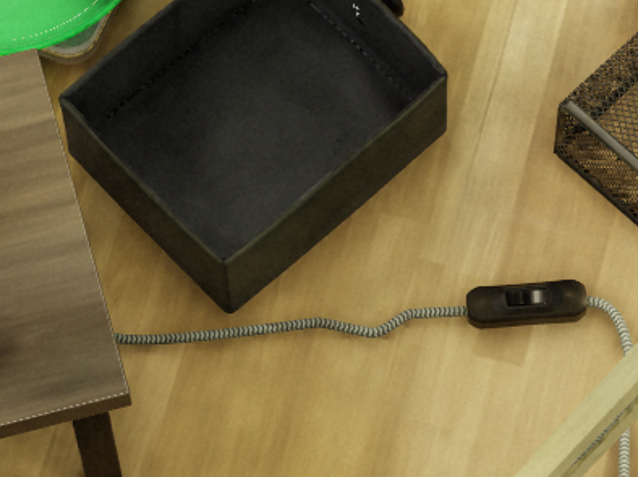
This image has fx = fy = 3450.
How far is it from pixel column 601, row 275 over to the black drawer at column 242, row 139?
Answer: 0.21 meters
What's the camera's distance to pixel column 191, row 212?
Answer: 1.85 meters
distance from camera to pixel column 450, row 337?
Answer: 1.84 meters
